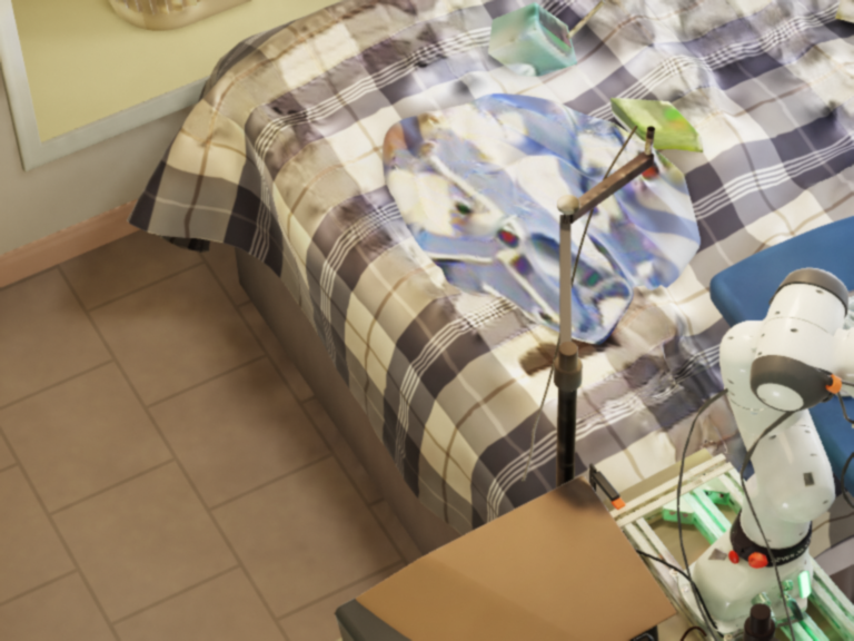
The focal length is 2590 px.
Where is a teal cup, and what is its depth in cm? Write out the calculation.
Position in the image: (526, 50)
Edges: (545, 10), (548, 73)
Span in pixels = √((548 − 545)² + (73 − 10)²) = 63 px
Physical span ≈ 12.6 cm
Depth = focal length × physical span ÷ span in pixels = 2590 × 12.6 ÷ 63 = 518.0 cm
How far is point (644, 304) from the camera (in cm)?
477.2
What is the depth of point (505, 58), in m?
5.192
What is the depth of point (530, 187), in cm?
496.6
